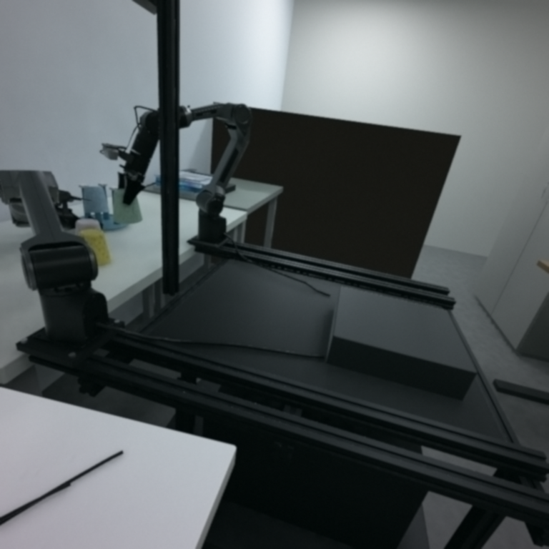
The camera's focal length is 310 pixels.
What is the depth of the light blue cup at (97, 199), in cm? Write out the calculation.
Actual span ≈ 8.3 cm
Opposite edges: (97, 186), (97, 212)
Span in the image = 212 − 186 = 26 px
Distance = focal length × actual span ÷ span in the image = 310 × 8.3 ÷ 26 = 99.0 cm
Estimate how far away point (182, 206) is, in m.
1.488
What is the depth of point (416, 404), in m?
0.562
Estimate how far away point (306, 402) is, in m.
0.524
